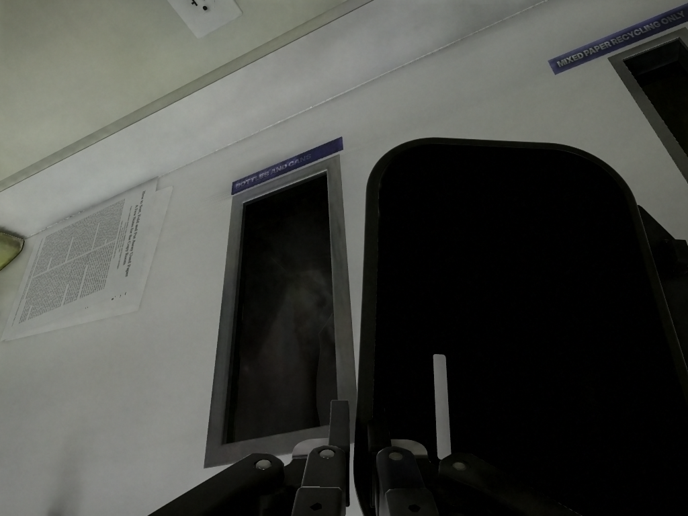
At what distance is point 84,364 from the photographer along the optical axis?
0.614 metres

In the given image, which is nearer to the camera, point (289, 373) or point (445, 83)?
point (445, 83)

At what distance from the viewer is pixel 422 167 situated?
252 mm

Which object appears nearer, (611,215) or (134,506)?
(611,215)

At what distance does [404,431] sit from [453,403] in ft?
0.133

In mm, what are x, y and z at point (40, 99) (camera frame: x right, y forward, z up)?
(-434, 673, 227)

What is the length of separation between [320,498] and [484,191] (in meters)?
0.198

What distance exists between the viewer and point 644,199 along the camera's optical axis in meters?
0.397

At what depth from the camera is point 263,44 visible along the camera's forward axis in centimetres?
62.5

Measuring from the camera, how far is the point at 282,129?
68.3 cm

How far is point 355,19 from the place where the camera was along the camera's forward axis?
1.890 ft

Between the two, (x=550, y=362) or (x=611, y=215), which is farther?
(x=550, y=362)

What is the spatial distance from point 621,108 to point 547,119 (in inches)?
2.57

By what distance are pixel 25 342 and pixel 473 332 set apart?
0.669 meters

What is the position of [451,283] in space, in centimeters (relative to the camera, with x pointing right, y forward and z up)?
(8.2, 35.6, -1.9)

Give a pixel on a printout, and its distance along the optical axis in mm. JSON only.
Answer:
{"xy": [100, 312], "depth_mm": 653}

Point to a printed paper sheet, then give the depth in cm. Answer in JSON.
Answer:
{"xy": [107, 237], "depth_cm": 74.0}

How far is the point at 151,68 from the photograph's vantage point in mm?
645

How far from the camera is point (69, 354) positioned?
63.9 centimetres
